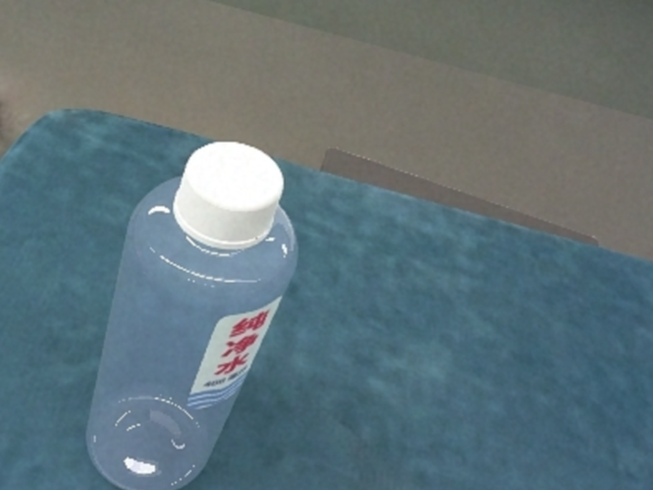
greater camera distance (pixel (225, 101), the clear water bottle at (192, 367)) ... pixel (225, 101)
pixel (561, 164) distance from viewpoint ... 2.07 m
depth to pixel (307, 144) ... 1.86 m
